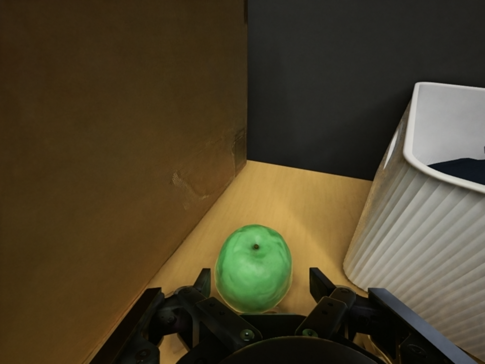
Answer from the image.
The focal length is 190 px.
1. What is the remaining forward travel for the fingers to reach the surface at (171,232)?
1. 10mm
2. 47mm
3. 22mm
2. 47mm
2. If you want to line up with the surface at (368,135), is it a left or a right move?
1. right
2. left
1. right
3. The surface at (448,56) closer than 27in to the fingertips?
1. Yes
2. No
1. Yes
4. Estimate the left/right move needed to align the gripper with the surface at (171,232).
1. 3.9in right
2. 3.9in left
2. 3.9in left
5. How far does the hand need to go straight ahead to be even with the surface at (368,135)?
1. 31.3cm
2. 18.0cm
2. 18.0cm
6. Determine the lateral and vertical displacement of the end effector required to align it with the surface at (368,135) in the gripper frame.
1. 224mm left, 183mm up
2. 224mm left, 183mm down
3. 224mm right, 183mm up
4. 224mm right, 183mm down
3. 224mm right, 183mm up
